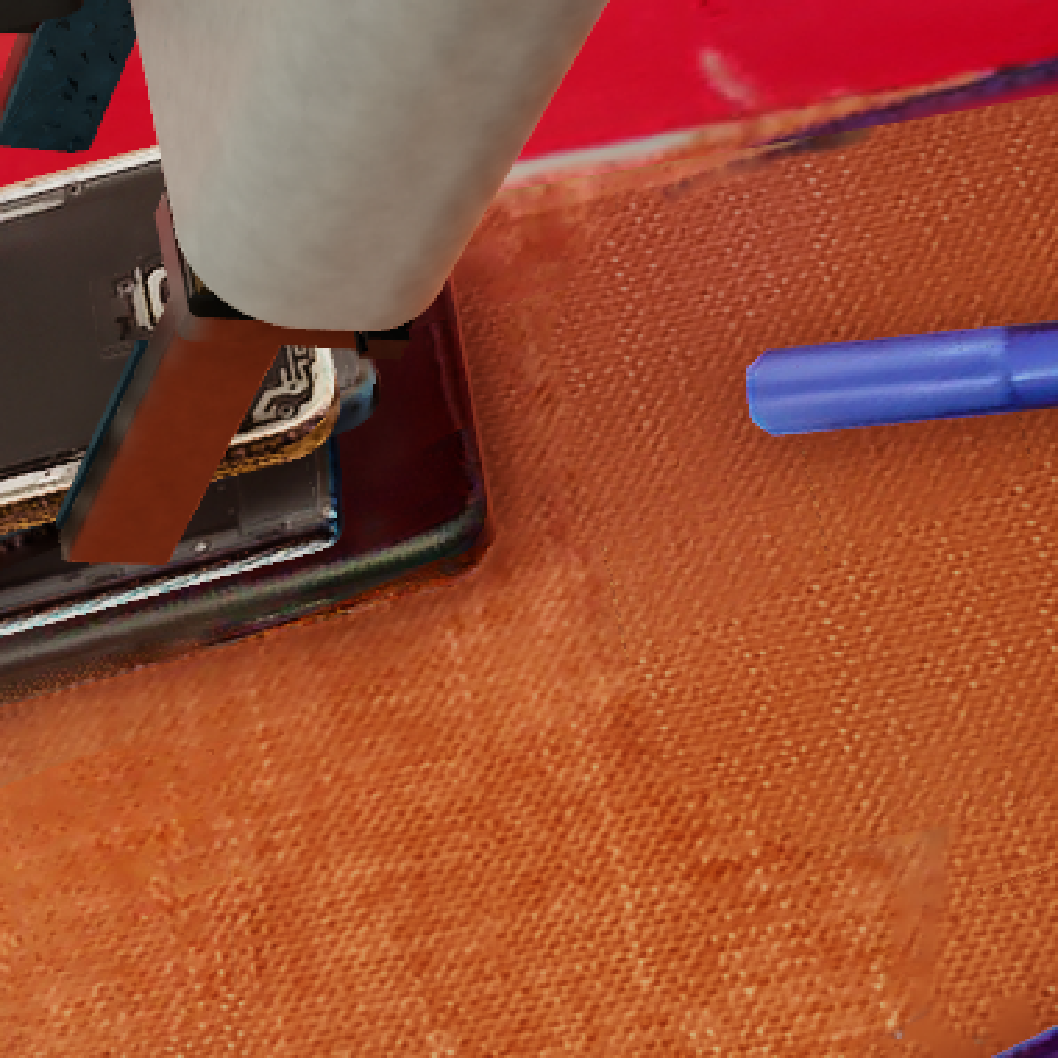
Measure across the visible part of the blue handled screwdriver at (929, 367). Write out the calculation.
Real size ≈ 1.5 cm
Edges: (926, 334), (935, 419)
Apparent size = sqrt((935 - 926)^2 + (419 - 334)^2) = 85 px
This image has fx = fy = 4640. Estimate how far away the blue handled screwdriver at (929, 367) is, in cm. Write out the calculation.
Depth = focal length * real size / apparent size = 4640 * 1.5 / 85 = 81.9 cm
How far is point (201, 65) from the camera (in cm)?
70.9
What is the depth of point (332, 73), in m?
0.671
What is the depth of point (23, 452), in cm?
83.9
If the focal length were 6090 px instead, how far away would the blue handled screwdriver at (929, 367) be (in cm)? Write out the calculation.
Depth = focal length * real size / apparent size = 6090 * 1.5 / 85 = 107.5 cm
